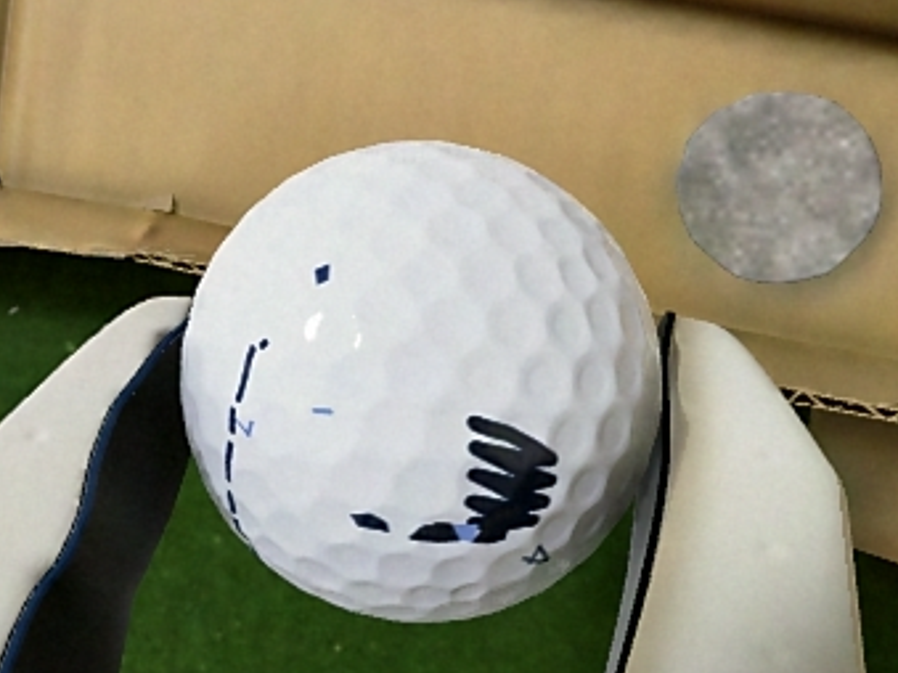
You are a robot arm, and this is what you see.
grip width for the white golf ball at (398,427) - 4.0 cm
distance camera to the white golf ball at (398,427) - 8.4 cm
